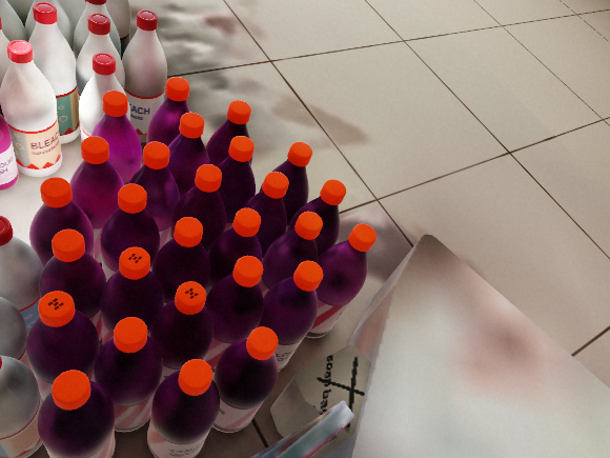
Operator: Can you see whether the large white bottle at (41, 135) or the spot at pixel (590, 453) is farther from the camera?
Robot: The large white bottle at (41, 135) is further away.
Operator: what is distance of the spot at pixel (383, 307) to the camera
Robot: Depth: 0.674 metres.
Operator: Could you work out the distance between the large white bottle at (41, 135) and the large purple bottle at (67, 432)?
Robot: ~0.444 metres
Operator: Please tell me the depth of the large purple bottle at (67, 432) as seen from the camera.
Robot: Its depth is about 0.465 metres.
